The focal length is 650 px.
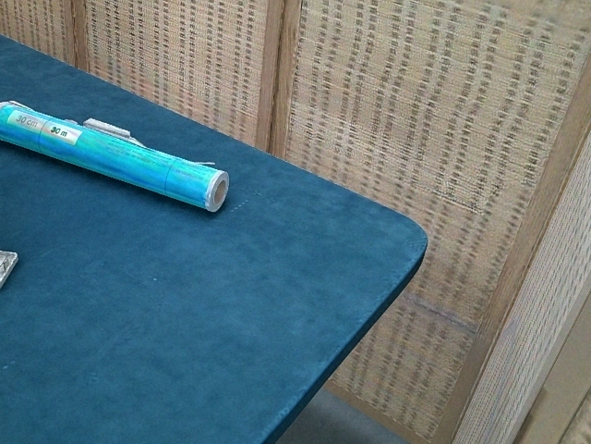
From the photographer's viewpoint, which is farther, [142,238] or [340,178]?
[340,178]

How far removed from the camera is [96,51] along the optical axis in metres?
1.338

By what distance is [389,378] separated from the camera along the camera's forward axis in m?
1.299

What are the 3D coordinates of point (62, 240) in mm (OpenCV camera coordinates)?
(-236, 18, 652)

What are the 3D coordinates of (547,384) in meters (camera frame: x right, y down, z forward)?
(0.182, 0.117, 0.467)

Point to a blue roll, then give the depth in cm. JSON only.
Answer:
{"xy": [143, 169], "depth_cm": 71.0}

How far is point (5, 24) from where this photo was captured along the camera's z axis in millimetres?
1521

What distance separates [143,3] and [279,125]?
0.350m

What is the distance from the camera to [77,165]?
0.749m

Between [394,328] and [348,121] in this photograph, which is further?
[394,328]

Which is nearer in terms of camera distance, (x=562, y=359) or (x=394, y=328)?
(x=562, y=359)

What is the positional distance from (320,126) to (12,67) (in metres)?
0.497

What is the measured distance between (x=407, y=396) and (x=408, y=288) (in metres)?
0.261

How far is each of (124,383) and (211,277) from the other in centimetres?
14.7

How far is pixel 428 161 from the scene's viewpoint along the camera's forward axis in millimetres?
1028

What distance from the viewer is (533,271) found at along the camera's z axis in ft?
2.938

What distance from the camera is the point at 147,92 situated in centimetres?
131.4

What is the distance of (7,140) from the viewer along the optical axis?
76.7cm
